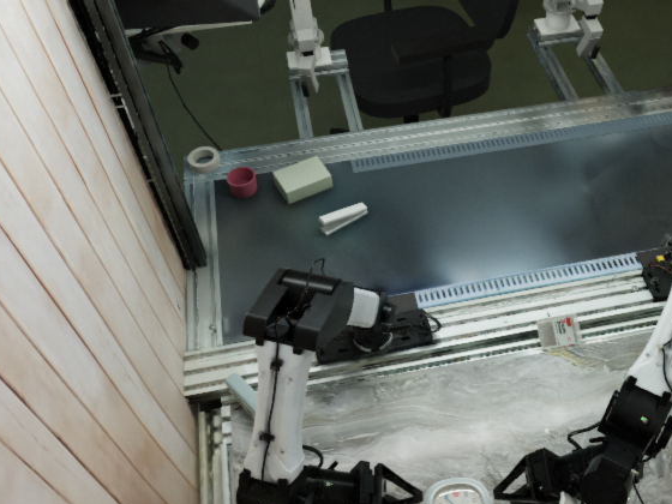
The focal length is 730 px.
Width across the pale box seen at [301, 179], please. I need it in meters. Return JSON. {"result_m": 0.11}
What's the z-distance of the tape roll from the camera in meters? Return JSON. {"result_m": 1.54}
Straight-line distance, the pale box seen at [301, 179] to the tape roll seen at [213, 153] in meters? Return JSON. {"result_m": 0.22}
